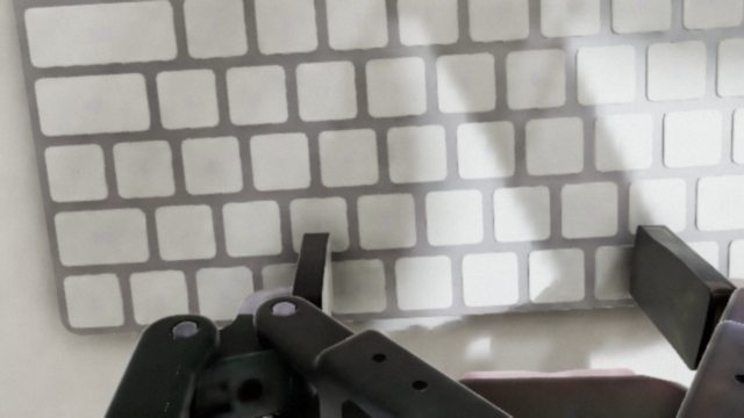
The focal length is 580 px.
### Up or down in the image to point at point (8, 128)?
Up.

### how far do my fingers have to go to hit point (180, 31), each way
8 cm left; 6 cm up; 1 cm forward.

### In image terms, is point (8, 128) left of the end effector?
Yep.

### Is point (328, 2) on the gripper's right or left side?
Left.

